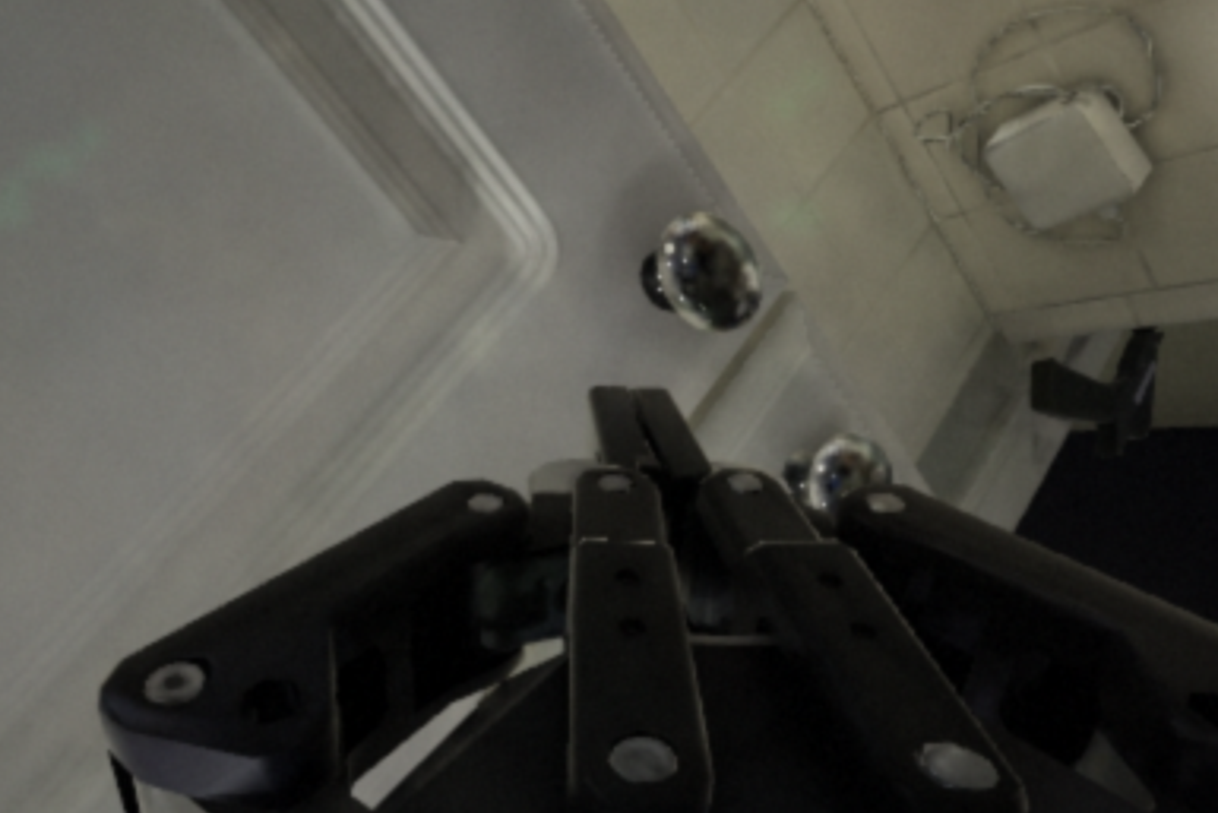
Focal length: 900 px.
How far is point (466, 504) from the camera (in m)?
0.12
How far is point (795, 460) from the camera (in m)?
0.27
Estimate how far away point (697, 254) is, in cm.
21.4
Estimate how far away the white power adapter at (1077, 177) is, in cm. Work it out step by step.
Actual span ~ 10.0 cm
Edges: (1032, 108), (1105, 218)
Apparent span = sqrt((1105 - 1032)**2 + (218 - 108)**2) = 132 px
Distance = focal length * actual span / apparent span = 900 * 10.0 / 132 = 68.2 cm
